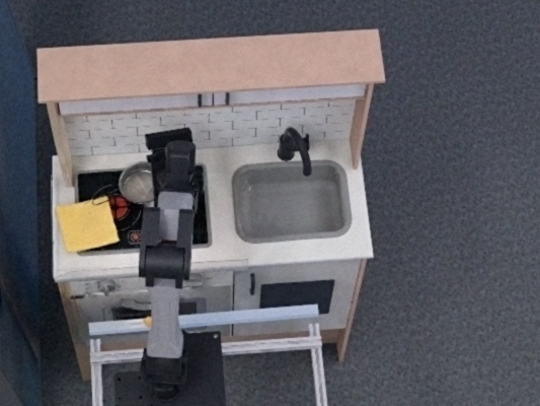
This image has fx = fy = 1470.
Q1. distance camera the silver pot seen at (131,179)
Options: 6.3 m | 26.6 m | 13.0 m | 3.1 m
A1. 3.1 m

Q2. Depth estimate for the spot at (41,321), please.
Options: 3.7 m | 5.7 m
A2. 3.7 m

Q3. If I drew a straight line from the spot at (41,321) to the spot at (129,128), how long would it be?
Options: 0.8 m | 1.6 m
A3. 0.8 m

